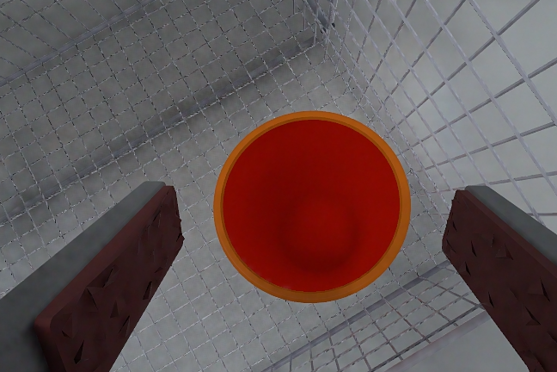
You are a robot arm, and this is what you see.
The camera is separated from the orange cup by one hundred sixty-four millimetres.
The orange cup has a width of sixty-nine millimetres.
